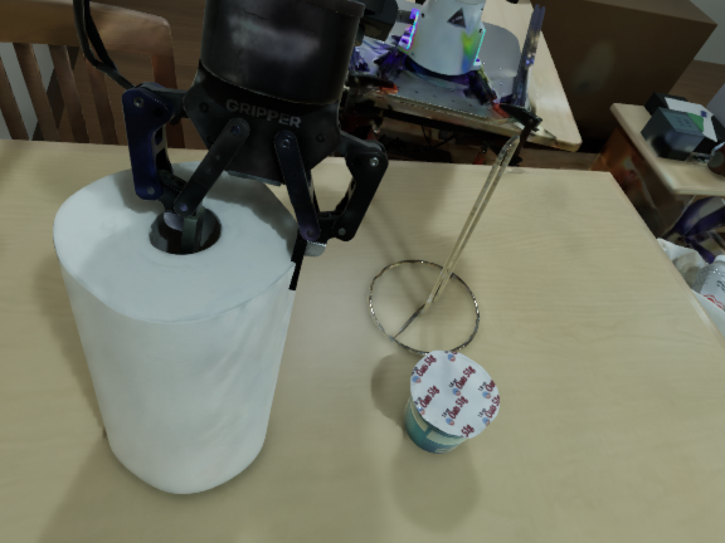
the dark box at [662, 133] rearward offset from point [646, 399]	39.9 inches.
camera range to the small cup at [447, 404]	19.4 inches.
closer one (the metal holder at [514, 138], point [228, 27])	Point [228, 27].
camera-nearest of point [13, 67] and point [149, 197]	Point [149, 197].
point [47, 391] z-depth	20.3 inches.
